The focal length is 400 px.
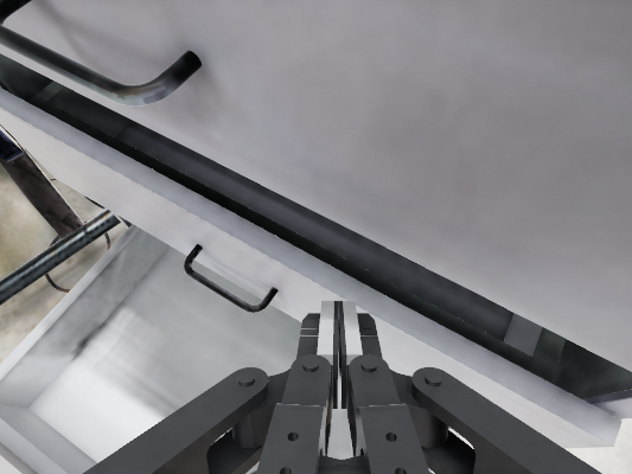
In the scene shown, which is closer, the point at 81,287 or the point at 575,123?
the point at 575,123

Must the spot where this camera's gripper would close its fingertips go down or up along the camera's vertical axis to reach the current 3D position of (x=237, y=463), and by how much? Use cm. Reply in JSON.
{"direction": "down", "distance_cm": 2.6}

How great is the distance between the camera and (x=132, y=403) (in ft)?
1.967

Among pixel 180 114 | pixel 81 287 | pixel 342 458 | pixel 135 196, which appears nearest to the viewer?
pixel 180 114

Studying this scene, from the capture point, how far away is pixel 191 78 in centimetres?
16.6

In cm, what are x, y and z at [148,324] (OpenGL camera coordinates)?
(-26.6, -13.9, -65.5)

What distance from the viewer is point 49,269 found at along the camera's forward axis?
78.1 cm

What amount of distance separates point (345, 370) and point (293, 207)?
1.107 feet

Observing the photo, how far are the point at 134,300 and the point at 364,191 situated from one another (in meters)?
0.615

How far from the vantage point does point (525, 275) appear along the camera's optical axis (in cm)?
14.8

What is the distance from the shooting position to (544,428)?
276 millimetres

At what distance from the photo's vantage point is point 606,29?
0.240 ft

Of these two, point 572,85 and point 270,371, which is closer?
point 572,85

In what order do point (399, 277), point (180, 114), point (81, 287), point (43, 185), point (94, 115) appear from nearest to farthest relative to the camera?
1. point (180, 114)
2. point (399, 277)
3. point (94, 115)
4. point (81, 287)
5. point (43, 185)

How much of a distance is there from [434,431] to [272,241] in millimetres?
214

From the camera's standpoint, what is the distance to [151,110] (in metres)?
0.211

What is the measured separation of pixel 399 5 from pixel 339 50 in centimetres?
2.4

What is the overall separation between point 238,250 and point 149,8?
211 millimetres

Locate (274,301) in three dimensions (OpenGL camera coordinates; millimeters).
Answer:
(-42, -67, -416)

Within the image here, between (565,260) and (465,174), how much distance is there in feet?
0.148

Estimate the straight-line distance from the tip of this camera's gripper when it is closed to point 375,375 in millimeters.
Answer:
44

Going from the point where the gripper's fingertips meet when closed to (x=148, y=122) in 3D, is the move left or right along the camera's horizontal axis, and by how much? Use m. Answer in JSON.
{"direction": "left", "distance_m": 0.100}

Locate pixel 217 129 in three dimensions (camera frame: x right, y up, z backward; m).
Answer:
(-0.045, 0.050, -0.188)

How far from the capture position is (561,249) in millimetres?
126

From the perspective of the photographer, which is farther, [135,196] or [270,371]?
[270,371]

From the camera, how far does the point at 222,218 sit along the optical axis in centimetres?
32.0

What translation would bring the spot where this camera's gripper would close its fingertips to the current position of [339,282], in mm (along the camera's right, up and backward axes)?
(9, 4, -132)
